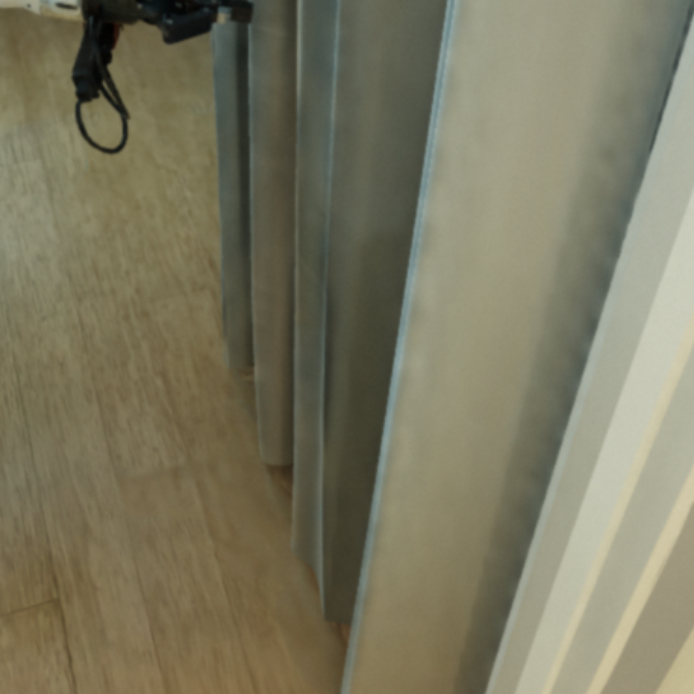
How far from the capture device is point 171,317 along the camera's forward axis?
8.177 feet

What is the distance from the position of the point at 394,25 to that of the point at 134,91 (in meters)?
1.966

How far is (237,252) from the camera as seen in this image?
204.1 centimetres

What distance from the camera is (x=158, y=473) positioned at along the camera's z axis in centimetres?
227.2

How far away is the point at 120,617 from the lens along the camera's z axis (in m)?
2.104

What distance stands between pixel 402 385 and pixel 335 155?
25.4 cm

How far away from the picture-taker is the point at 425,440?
117.9 centimetres

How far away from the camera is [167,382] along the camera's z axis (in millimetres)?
2395

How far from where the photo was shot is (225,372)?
2413 millimetres

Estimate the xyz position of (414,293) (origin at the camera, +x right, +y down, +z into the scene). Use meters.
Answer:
(0.058, -0.047, 1.018)

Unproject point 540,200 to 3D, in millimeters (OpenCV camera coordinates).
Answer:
(149, -113, 909)

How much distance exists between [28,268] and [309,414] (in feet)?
3.587

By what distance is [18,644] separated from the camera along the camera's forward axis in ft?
6.797

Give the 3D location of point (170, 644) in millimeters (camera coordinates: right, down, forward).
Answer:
(-297, 496, 2077)

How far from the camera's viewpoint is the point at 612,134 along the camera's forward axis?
849mm

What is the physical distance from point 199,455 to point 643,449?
1.552m
